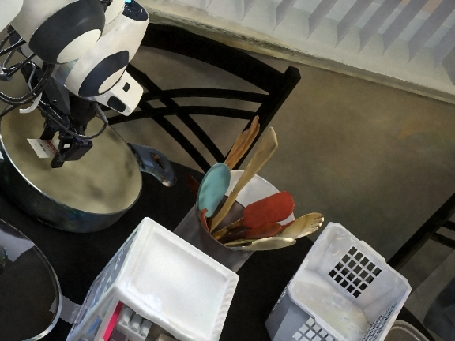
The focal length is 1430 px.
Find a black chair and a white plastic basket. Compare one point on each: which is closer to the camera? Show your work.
Black chair: at (270, 105), depth ≈ 290.1 cm
White plastic basket: at (298, 317), depth ≈ 242.8 cm
Comparison: 242.8 < 290.1
Answer: white plastic basket
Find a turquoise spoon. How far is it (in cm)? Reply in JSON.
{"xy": [209, 189], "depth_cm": 231.0}
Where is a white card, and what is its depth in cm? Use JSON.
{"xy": [46, 150], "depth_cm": 244.9}
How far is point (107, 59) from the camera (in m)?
2.189
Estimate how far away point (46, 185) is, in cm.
244.8
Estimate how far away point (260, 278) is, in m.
2.588
